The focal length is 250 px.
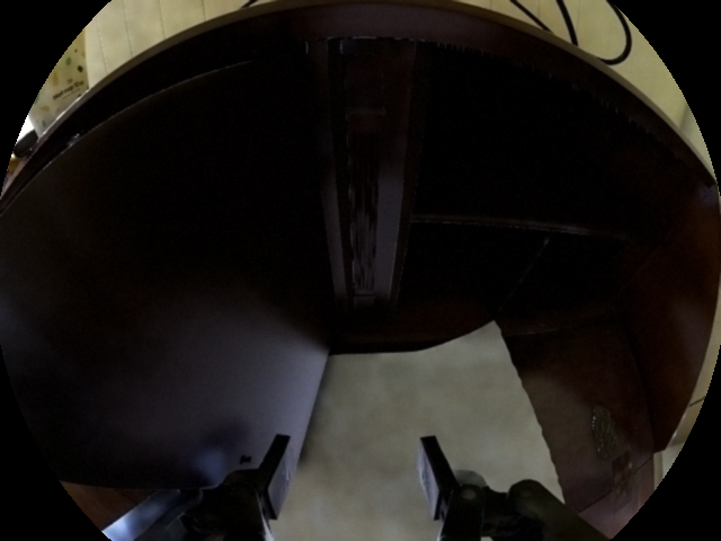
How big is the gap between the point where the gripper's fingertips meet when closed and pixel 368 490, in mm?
103

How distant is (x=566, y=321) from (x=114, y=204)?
0.369 metres

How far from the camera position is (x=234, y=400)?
0.076 m

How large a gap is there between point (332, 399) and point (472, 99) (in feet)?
1.360

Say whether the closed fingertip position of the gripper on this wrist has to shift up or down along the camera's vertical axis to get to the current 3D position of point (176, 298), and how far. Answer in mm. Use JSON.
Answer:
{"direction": "up", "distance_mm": 79}

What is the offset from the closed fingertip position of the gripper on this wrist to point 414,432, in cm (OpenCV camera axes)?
(4.7, 5.2, 8.0)

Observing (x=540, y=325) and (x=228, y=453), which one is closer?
(x=228, y=453)

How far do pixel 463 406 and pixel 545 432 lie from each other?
0.324ft

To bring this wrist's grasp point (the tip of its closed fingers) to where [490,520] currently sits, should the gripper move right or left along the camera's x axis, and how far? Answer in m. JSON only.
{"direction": "right", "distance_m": 0.043}

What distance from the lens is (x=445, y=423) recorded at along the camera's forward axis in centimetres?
18.5

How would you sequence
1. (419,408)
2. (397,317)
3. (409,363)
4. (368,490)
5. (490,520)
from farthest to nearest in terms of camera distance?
(397,317) → (409,363) → (419,408) → (368,490) → (490,520)

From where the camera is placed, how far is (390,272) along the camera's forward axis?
189 millimetres

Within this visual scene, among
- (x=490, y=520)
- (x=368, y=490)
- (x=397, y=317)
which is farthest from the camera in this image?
(x=397, y=317)

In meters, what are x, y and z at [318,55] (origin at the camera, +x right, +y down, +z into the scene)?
(-0.018, -0.091, 0.079)

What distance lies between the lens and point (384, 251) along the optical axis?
17.2 cm

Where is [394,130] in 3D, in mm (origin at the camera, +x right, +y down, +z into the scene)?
(16, -67, 107)

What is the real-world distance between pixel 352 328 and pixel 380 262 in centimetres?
9.2

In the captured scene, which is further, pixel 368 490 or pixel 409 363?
pixel 409 363

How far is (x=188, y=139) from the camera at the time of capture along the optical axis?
0.043 metres

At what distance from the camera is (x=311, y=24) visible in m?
0.062

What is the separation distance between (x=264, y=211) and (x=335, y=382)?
6.96 inches

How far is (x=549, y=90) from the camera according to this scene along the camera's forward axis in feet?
0.801

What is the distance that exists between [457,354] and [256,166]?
0.230 metres

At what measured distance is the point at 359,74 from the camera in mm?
84

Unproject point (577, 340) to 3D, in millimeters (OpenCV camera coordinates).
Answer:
(266, 86, 222)

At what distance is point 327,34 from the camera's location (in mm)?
67

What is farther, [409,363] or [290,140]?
[409,363]
